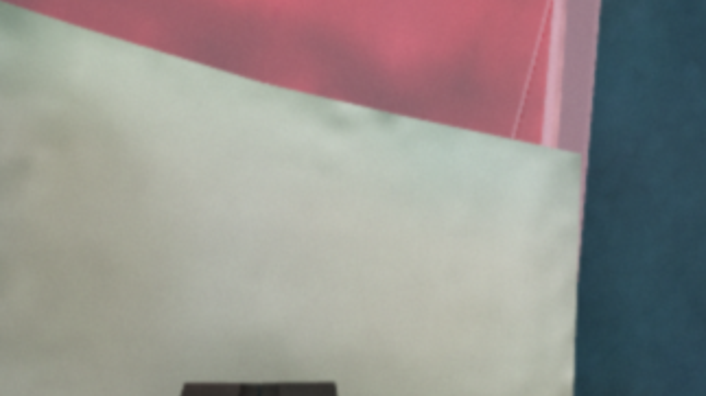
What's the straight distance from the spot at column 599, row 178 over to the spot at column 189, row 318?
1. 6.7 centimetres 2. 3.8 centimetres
1
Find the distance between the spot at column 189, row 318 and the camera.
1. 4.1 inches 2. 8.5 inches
1
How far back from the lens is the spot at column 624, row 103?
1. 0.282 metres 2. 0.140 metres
2
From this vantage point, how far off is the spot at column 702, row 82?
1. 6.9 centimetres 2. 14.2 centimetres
2
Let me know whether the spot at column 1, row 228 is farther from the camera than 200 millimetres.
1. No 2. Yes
1
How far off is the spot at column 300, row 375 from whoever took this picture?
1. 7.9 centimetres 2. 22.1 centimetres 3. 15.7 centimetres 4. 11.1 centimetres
4
